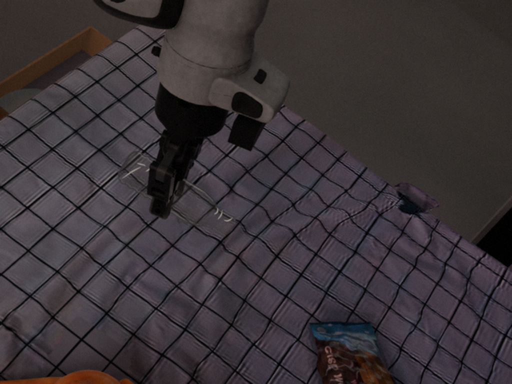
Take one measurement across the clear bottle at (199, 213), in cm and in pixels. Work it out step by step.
Actual span ≈ 3.7 cm
Opposite edges: (193, 224), (210, 196)
Span in the image = √((210 - 193)² + (224 - 196)²) = 33 px
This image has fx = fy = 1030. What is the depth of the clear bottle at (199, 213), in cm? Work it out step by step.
Depth = focal length × actual span / span in the image = 1030 × 3.7 / 33 = 115.5 cm
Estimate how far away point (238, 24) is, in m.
0.949
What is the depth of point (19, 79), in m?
2.070
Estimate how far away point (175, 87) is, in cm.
100.1
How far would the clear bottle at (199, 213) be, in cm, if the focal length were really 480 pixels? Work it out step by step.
Depth = focal length × actual span / span in the image = 480 × 3.7 / 33 = 53.8 cm
